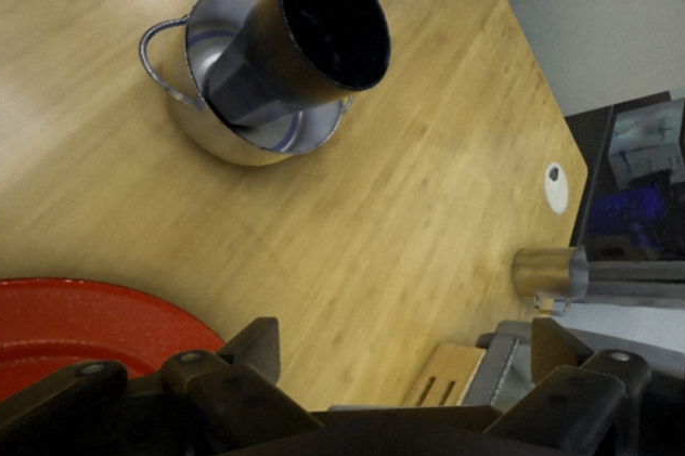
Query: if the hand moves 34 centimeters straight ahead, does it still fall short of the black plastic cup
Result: no
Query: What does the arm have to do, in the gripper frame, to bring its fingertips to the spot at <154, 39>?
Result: left: 17.2 centimeters, then up: 16.1 centimeters, then forward: 14.0 centimeters
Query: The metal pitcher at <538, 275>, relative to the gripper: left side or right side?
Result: right
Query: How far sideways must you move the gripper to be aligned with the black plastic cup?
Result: left: 6.5 centimeters
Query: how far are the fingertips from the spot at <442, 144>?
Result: 37.8 centimeters
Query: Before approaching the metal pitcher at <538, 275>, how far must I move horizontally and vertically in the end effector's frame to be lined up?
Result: right: 18.4 centimeters, then down: 5.1 centimeters
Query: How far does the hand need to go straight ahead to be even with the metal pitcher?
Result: 40.5 centimeters
